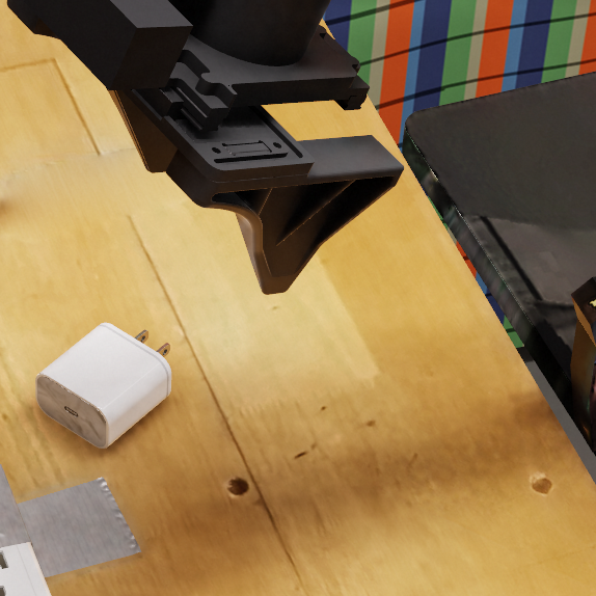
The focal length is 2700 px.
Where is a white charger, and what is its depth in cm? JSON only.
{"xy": [124, 375], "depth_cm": 117.6}
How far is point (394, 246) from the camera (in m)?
1.289
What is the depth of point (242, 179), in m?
0.934
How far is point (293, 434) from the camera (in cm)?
119.6
